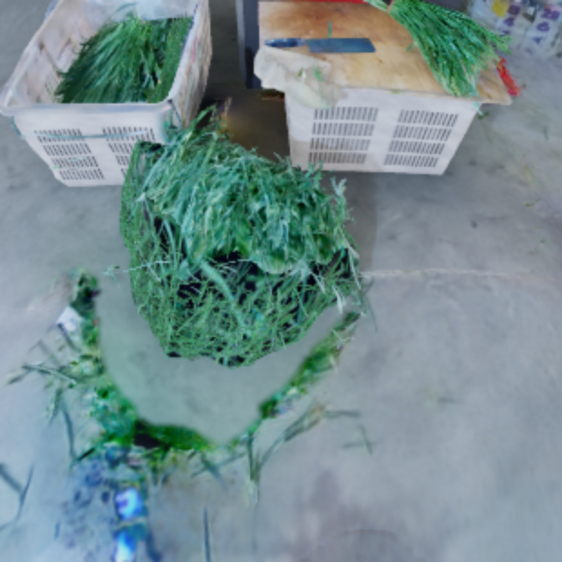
The camera sees the beige cloth @ (290, 71) at a depth of one hundred six centimetres.
The white plastic crate @ (86, 0) lies at roughly one hundred thirty-six centimetres from the camera.
The distance between the lens and point (64, 131) is one hundred ten centimetres.
Point (98, 118) has a depth from the camera of one hundred six centimetres.
The distance of point (294, 426) from the white plastic crate @ (86, 0) is about one hundred forty-seven centimetres.
From where the picture was taken, point (158, 338) is about one hundred ten centimetres away.
In this image, point (385, 115) is behind point (171, 249) by roughly seventeen centimetres.
